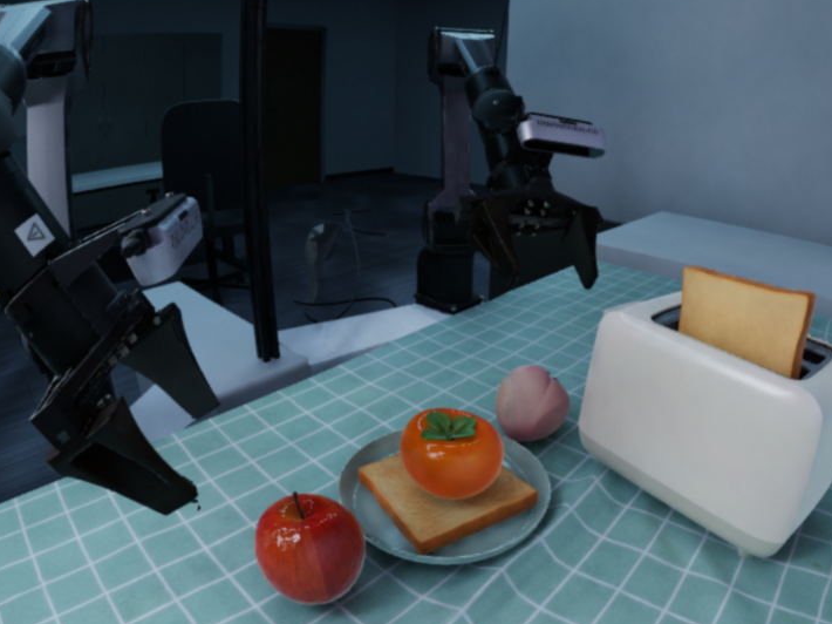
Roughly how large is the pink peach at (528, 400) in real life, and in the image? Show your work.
Real size ≈ 7.5 cm
Opposite edges: (513, 369), (547, 436)
Size in pixels = √((547 - 513)² + (436 - 369)²) = 75 px
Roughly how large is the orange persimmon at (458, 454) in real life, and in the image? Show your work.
Real size ≈ 8.2 cm
Opposite edges: (399, 445), (502, 462)
Size in pixels = √((502 - 399)² + (462 - 445)²) = 104 px
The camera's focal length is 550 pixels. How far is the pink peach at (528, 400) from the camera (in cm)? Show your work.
Depth = focal length · real size / size in pixels = 550 · 7.5 / 75 = 55.0 cm
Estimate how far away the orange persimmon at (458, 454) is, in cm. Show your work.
Depth = focal length · real size / size in pixels = 550 · 8.2 / 104 = 43.4 cm
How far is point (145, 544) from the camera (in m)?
0.355
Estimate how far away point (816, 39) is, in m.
1.263
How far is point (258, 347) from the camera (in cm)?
84.9
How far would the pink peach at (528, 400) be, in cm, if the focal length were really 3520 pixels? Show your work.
Depth = focal length · real size / size in pixels = 3520 · 7.5 / 75 = 352.0 cm
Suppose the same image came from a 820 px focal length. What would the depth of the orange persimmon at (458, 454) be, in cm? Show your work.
Depth = focal length · real size / size in pixels = 820 · 8.2 / 104 = 64.7 cm
